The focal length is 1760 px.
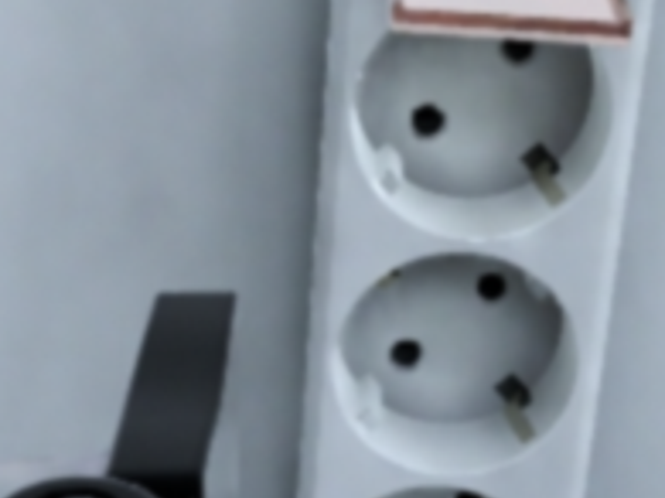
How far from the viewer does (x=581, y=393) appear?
0.286m

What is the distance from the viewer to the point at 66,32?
30.6cm

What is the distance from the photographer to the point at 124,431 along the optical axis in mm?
129

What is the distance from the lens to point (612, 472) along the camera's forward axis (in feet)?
1.110

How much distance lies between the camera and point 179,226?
32.0cm

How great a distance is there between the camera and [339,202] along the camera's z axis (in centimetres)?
27.4

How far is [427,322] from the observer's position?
11.85 inches

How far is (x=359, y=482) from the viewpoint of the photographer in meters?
0.292
